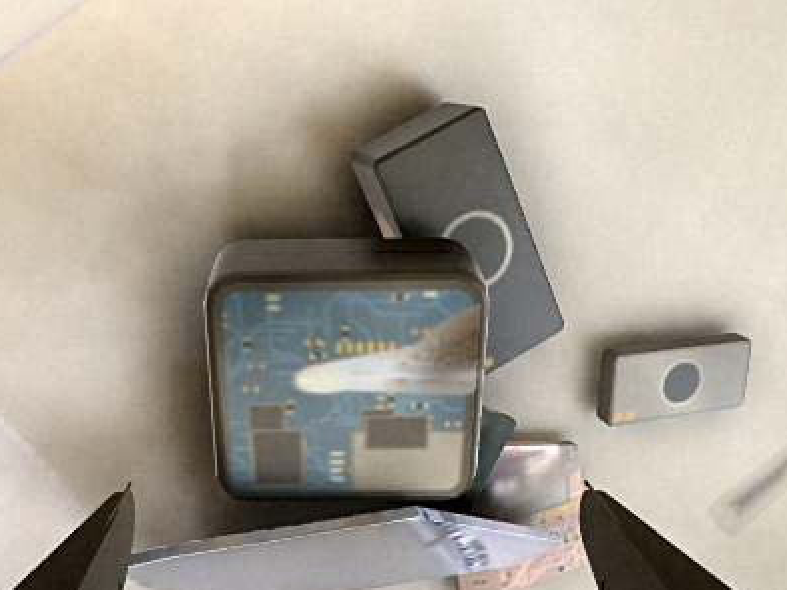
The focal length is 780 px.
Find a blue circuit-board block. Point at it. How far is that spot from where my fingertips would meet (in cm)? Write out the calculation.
Where the fingertips would meet: at (353, 492), depth ≈ 9.7 cm
Blue circuit-board block: at (293, 353), depth ≈ 11.1 cm
Forward = object depth − fingertip depth = 11.1 − 9.7 = 1.4 cm
Right of the fingertips ≈ -0.8 cm
Down from the fingertips ≈ -1.5 cm
Total distance = √(forward² + right² + down²) = √(1.4² + (-0.8)² + (-1.5)²) = 2.2 cm
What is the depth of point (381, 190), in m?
0.118
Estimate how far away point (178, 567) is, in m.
0.114
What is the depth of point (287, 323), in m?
0.109
